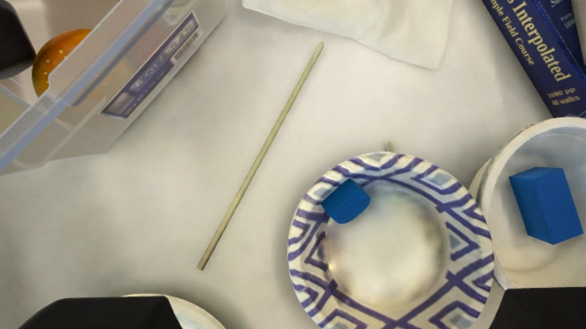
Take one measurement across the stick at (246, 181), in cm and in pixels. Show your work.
Actual size ≈ 21.7 cm
Edges: (199, 269), (323, 41)
Size in pixels = √((323 − 199)² + (269 − 41)²) = 260 px
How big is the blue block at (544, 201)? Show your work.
Actual size ≈ 6.8 cm
Edges: (533, 167), (558, 242)
Size in pixels = √((558 − 533)² + (242 − 167)²) = 79 px
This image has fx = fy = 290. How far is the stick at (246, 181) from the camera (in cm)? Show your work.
Distance from the camera = focal length × actual size ÷ size in pixels = 290 × 21.7 ÷ 260 = 24.2 cm
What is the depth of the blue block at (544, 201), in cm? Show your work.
Distance from the camera = focal length × actual size ÷ size in pixels = 290 × 6.8 ÷ 79 = 25.0 cm
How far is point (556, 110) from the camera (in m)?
0.277
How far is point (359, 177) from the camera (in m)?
0.226
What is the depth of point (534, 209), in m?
0.252
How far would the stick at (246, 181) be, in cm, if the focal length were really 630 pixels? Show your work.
Distance from the camera = focal length × actual size ÷ size in pixels = 630 × 21.7 ÷ 260 = 52.6 cm
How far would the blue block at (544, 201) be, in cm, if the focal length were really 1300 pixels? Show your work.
Distance from the camera = focal length × actual size ÷ size in pixels = 1300 × 6.8 ÷ 79 = 111.9 cm
